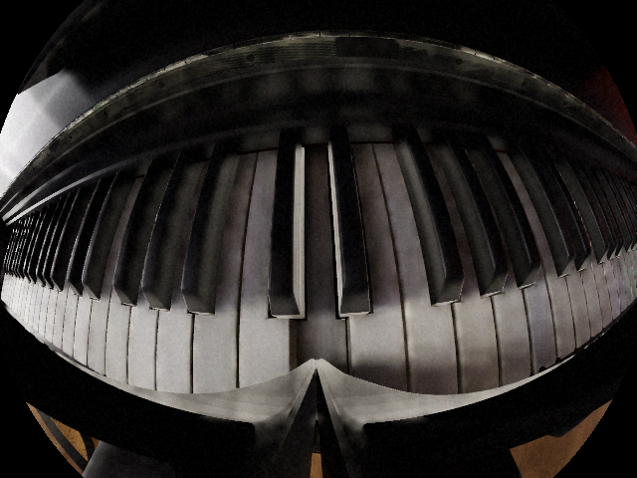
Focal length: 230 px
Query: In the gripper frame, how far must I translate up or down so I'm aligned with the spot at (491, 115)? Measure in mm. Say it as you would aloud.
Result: Up one hundred twenty millimetres.
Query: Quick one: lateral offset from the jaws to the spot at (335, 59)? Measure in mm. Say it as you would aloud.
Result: Right nine millimetres.
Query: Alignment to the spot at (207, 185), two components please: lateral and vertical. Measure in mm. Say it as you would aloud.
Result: Left fifty-six millimetres, up seventy millimetres.
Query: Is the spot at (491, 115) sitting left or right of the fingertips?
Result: Right.
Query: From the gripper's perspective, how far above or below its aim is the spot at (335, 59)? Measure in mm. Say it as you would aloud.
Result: Up one hundred thirty-one millimetres.
